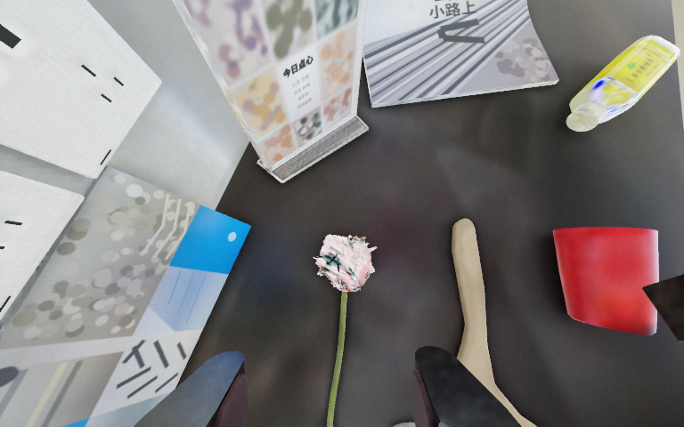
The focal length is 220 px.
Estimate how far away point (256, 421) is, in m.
0.229
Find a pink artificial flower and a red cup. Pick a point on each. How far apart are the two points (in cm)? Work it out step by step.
Pink artificial flower: at (354, 269), depth ≈ 21.9 cm
Red cup: at (601, 299), depth ≈ 21.5 cm
Difference across the image ≈ 24.6 cm
Depth difference = 21.9 − 21.5 = 0.4 cm
Total distance = √(difference across the image² + depth difference²) = √(24.6² + 0.4²) = 24.6 cm
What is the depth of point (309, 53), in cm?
18.9
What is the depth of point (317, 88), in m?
0.228
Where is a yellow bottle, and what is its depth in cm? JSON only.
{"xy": [655, 60], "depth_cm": 29.0}
